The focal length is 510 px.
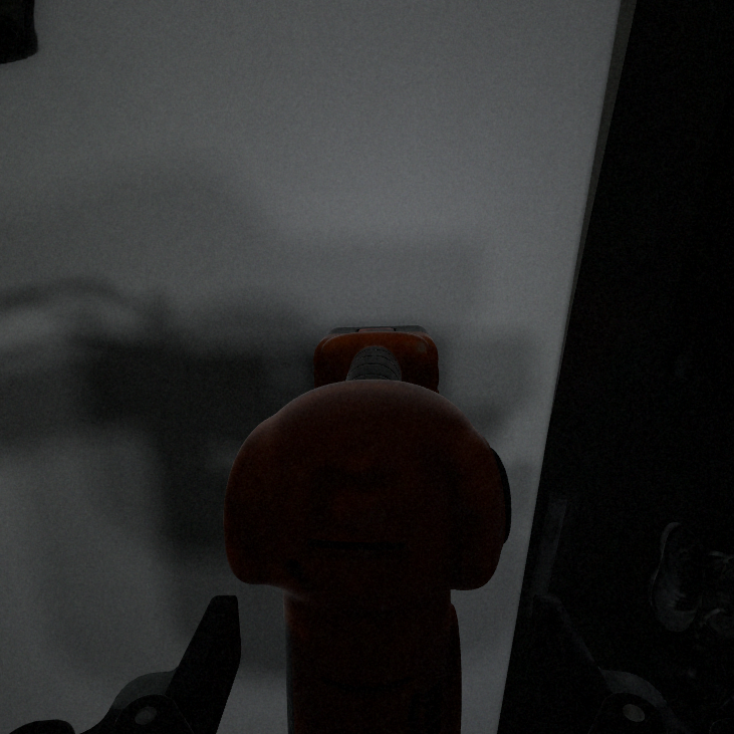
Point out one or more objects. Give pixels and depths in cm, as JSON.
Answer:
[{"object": "hand drill", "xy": [402, 467], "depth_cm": 12.3}]

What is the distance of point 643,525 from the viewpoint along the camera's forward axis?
129.1 cm

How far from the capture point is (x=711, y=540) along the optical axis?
128.2 cm

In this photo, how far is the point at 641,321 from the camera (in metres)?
1.199

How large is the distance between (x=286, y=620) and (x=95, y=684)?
1.304 ft

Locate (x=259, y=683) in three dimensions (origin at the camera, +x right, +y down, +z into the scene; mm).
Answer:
(-87, 257, 421)

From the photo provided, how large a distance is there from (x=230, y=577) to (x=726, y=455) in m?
1.297

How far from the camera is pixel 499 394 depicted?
1.212 feet

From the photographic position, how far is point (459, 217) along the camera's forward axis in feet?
1.143

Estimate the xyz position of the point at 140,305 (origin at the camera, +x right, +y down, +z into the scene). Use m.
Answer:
(-0.162, -0.044, 0.368)

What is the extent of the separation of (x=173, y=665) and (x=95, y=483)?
16.3 cm

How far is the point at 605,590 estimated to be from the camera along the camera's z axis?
4.355 ft

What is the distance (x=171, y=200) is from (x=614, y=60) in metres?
1.152

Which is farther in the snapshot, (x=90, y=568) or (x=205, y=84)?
(x=90, y=568)

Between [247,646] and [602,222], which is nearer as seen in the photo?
[247,646]

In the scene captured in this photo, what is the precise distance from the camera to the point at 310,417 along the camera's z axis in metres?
0.137

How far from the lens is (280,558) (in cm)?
12.5

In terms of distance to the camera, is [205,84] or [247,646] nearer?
[205,84]
